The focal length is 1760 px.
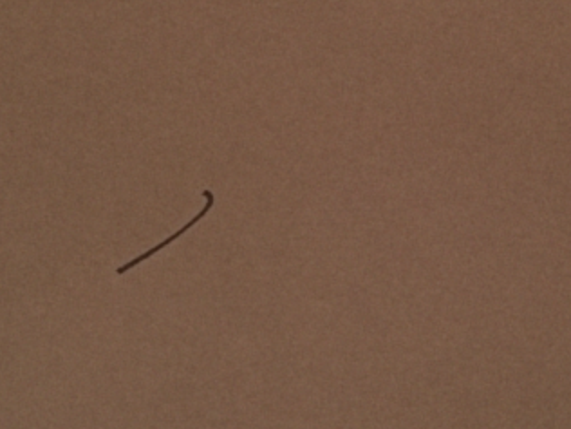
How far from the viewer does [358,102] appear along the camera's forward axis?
0.278 metres

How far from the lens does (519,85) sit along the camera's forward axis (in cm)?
27.8

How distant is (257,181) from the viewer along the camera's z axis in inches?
10.51

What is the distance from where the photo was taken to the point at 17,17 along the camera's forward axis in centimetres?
29.6

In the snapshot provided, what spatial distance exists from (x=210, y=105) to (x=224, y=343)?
0.048 m

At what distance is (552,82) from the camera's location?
279 millimetres

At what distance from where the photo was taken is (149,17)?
0.966ft

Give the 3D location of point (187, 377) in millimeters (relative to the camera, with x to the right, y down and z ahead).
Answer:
(-13, 22, 242)

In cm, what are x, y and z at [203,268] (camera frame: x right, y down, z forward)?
(-1.2, 0.8, 25.5)

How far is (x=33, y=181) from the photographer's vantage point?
0.884ft

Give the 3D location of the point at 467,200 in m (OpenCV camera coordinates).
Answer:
(0.027, -0.002, 0.262)

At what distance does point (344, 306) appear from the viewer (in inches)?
9.80

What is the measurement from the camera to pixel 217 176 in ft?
0.880
